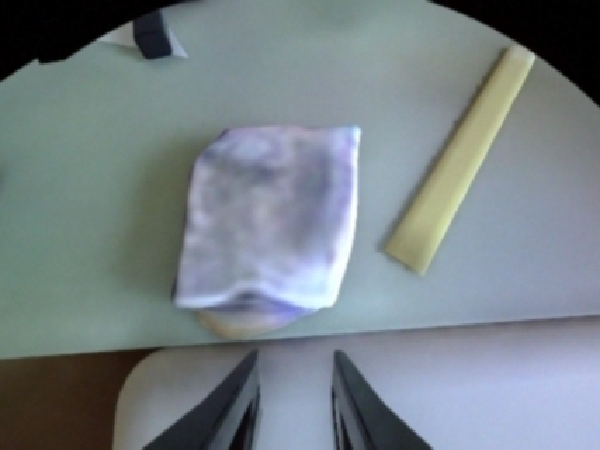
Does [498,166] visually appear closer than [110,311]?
No

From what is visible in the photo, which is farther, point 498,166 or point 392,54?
point 392,54

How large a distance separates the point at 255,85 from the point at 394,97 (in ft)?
0.435

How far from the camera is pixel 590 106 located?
0.183 meters

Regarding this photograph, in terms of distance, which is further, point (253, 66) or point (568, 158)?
point (253, 66)

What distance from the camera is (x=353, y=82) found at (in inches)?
8.19

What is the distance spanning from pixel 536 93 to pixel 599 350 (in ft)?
0.692

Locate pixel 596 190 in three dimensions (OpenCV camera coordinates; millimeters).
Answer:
(209, -24, 149)

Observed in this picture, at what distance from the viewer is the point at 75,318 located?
5.09 inches

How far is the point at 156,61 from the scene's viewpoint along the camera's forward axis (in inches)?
9.26

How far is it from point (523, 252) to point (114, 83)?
0.375 metres

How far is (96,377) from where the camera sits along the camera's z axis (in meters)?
0.825

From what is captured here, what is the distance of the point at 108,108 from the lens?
0.675 ft

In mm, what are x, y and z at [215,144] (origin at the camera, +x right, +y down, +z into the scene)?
(-55, -53, 143)

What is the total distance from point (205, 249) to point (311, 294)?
57 millimetres

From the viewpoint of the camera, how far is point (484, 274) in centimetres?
12.9

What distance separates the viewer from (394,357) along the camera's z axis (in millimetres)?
107
